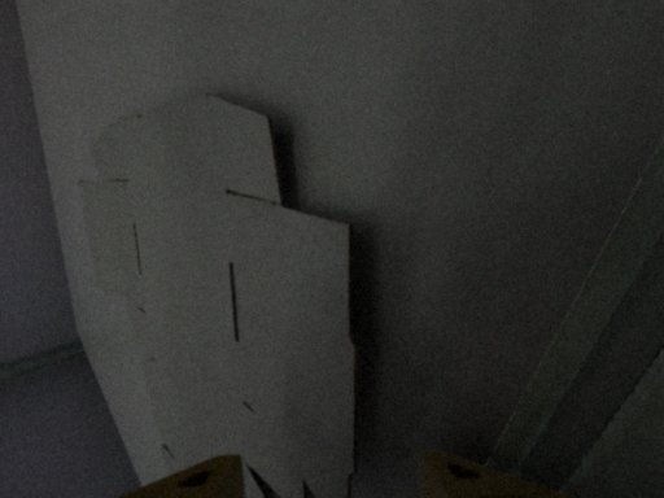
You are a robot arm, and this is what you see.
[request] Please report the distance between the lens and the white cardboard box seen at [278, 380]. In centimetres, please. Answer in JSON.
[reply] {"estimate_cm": 13.8}
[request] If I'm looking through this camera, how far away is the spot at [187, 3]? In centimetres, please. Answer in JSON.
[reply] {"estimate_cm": 14.8}
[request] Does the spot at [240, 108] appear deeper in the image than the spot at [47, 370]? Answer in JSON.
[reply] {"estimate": false}
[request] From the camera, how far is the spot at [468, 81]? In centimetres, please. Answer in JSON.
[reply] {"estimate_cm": 7.2}
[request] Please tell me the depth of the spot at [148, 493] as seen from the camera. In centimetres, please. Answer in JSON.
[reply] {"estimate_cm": 6.8}
